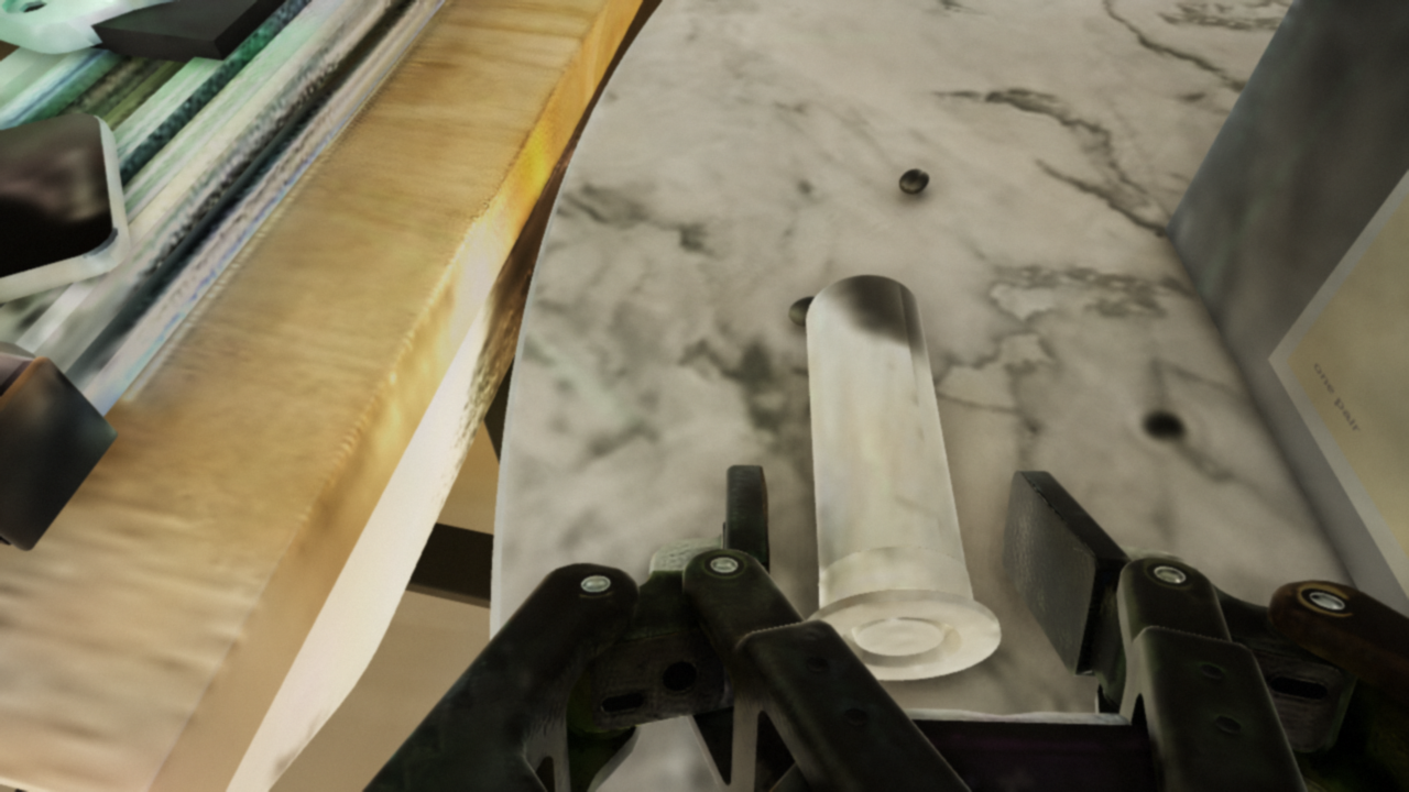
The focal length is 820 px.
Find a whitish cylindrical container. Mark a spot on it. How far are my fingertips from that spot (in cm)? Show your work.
Where the fingertips would meet: at (880, 502), depth ≈ 16.8 cm
Whitish cylindrical container: at (888, 543), depth ≈ 14.4 cm
Forward = object depth - fingertip depth = 14.4 - 16.8 = -2.4 cm
Right of the fingertips ≈ -0.4 cm
Down from the fingertips ≈ 0.4 cm
Straight-line distance = √(forward² + right² + down²) = √((-2.4)² + (-0.4)² + 0.4²) = 2.5 cm
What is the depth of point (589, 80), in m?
0.376
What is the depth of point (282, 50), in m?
0.284
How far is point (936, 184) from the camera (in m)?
0.251
